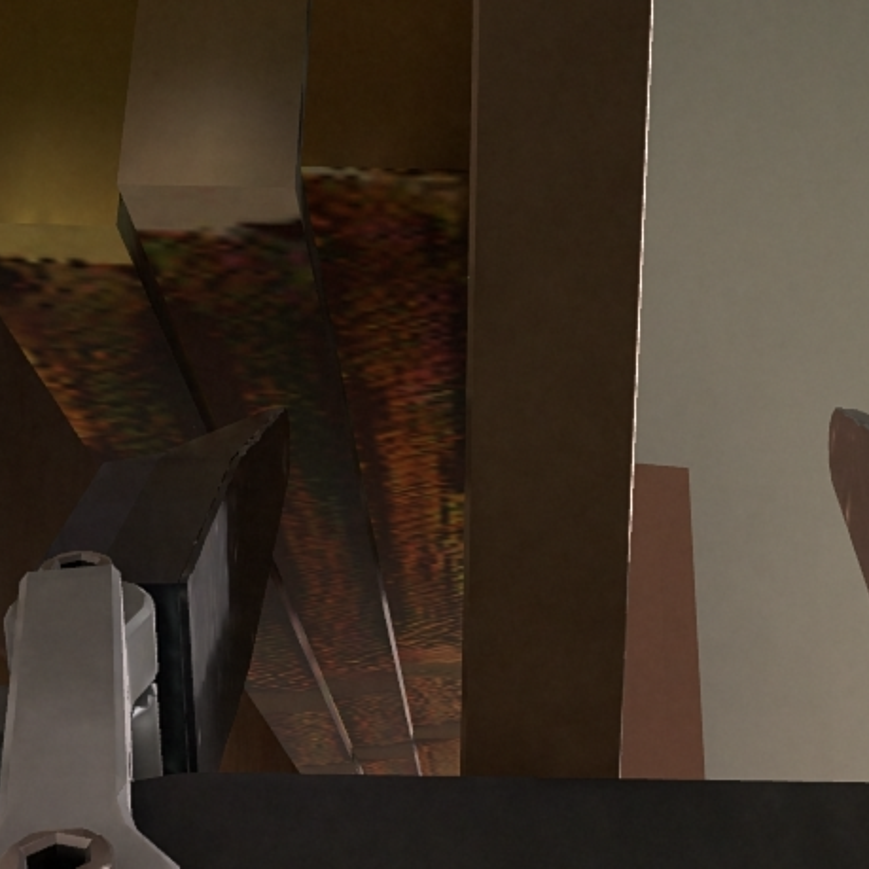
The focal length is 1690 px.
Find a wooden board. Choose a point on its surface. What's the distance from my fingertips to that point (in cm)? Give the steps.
Where the fingertips would meet: pixel (558, 432), depth ≈ 18.5 cm
Wooden board: pixel (549, 517), depth ≈ 14.1 cm
Ahead = object depth - fingertip depth = 14.1 - 18.5 = -4.4 cm
Right of the fingertips ≈ -0.2 cm
Down from the fingertips ≈ 0.4 cm
Distance = √(ahead² + right² + down²) = √((-4.4)² + (-0.2)² + 0.4²) = 4.4 cm
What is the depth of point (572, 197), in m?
0.13
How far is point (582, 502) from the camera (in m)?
0.14
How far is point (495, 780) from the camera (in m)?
0.09
